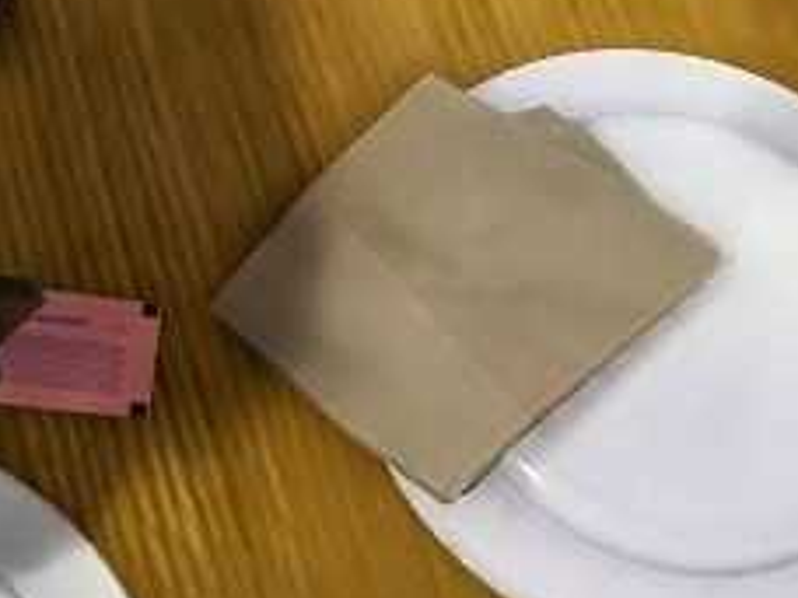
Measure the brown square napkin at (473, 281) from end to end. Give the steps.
True span ≈ 9.3 cm
Endpoints: (339, 157), (585, 384)
Apparent span = √((585 − 339)² + (384 − 157)²) = 335 px
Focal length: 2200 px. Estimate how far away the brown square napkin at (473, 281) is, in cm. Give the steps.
Distance = focal length × true span ÷ apparent span = 2200 × 9.3 ÷ 335 = 61.1 cm
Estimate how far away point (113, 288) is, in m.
0.611
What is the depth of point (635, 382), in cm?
60.2
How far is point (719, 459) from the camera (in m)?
0.593
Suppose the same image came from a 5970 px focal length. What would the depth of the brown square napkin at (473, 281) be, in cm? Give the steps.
Distance = focal length × true span ÷ apparent span = 5970 × 9.3 ÷ 335 = 165.7 cm
